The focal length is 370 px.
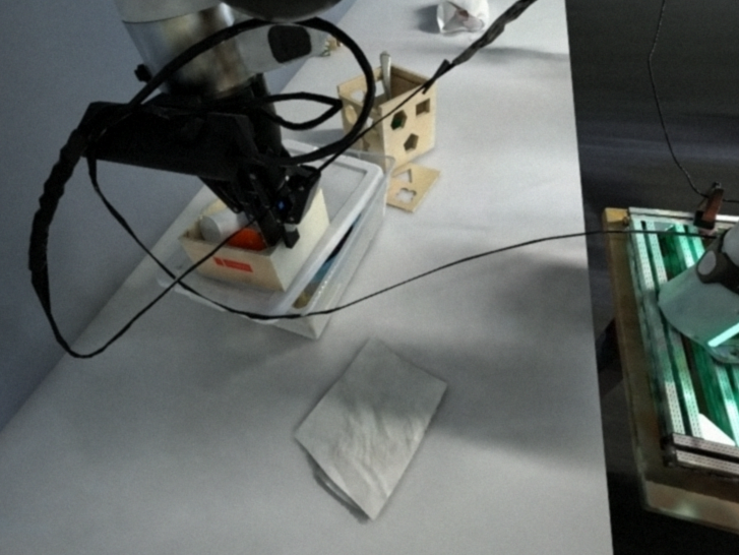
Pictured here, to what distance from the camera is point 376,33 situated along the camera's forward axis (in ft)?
4.107

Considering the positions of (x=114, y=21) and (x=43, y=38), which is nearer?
(x=43, y=38)

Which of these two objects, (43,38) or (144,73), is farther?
(43,38)

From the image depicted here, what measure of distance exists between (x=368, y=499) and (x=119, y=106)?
42.8 centimetres

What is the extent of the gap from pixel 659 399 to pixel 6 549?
34.48 inches

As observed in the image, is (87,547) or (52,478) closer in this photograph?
(87,547)

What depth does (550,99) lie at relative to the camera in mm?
898

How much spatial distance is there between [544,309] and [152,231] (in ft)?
2.295

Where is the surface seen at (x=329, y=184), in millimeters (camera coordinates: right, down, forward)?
(-64, -149, 592)

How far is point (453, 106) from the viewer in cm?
91.9

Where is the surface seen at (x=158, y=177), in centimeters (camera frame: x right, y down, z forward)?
(-39.6, -18.7, 69.0)

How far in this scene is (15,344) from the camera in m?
0.505

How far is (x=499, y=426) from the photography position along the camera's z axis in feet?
1.480

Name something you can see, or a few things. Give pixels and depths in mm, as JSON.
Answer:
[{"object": "crinkled rectangular sheet", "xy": [374, 438], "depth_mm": 449}]

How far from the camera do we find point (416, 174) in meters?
0.760

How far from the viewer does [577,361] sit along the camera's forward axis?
0.493m

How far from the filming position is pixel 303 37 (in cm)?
26.9

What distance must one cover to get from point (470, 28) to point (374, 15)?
38.0cm
